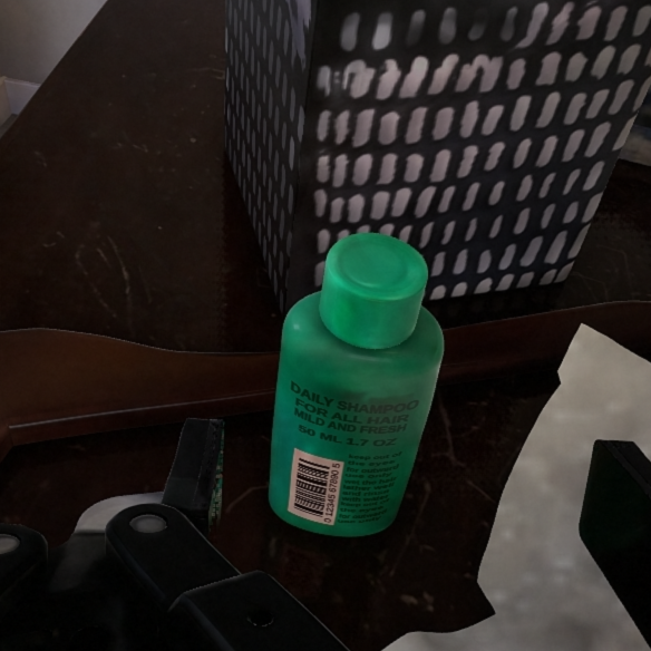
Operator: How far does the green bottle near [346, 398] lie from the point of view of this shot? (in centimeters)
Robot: 19.5 cm, roughly.
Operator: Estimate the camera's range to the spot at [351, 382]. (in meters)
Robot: I'd estimate 0.191 m.
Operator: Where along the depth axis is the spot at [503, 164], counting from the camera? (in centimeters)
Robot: Approximately 27.3 cm.
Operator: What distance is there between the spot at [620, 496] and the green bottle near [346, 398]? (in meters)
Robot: Around 0.068 m.
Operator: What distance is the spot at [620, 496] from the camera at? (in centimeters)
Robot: Looks like 14.9 cm.
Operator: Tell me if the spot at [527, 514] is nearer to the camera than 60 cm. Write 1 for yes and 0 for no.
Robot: 1
